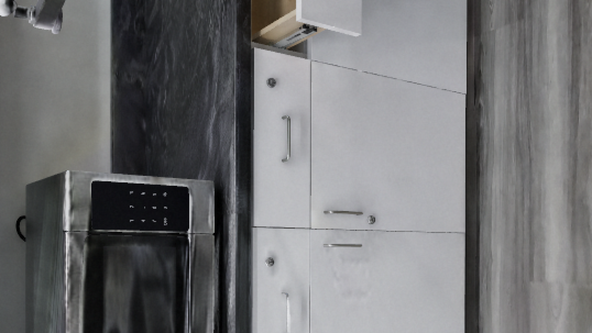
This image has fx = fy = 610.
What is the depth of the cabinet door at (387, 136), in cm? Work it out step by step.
Real size ≈ 40.9 cm
Endpoints: (386, 230), (389, 78)
Apparent size = √((389 - 386)² + (230 - 78)²) = 152 px
Depth = focal length × real size / apparent size = 610 × 40.9 / 152 = 164.1 cm
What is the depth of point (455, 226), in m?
1.776
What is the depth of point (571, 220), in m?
1.630
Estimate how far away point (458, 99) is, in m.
1.781
